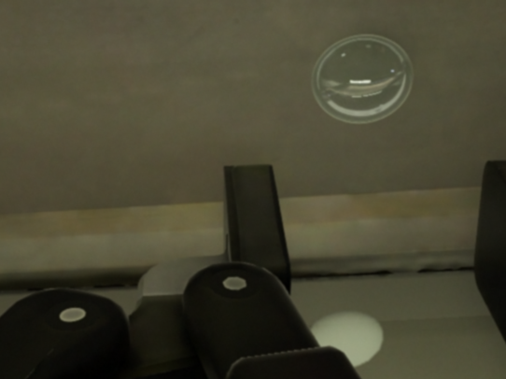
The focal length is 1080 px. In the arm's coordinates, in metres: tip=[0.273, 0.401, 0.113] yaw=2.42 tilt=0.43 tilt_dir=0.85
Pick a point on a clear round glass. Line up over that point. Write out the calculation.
Clear round glass: pixel (386, 77)
Where the gripper would land: (349, 67)
Gap right in the picture ~ 0.007 m
Gap up in the picture ~ -0.002 m
Picture right, in the arm's axes = (cos(yaw), sin(yaw)) = (cos(2.42), sin(2.42)) = (-0.751, 0.661)
Picture up, in the arm's axes = (-sin(yaw), cos(yaw)) = (-0.661, -0.751)
Move = gap right * picture right + gap up * picture up = 0.007 * (-0.751, 0.661) + (-0.002) * (-0.661, -0.751) = (-0.004, 0.006) m
New position = tip + move = (0.273, 0.401) + (-0.004, 0.006) = (0.269, 0.407) m
Distance to move = sqrt((-0.004)**2 + 0.006**2) = 0.007 m
Lined up before moving (within 0.02 m)? 0.007 < 0.02, so yes
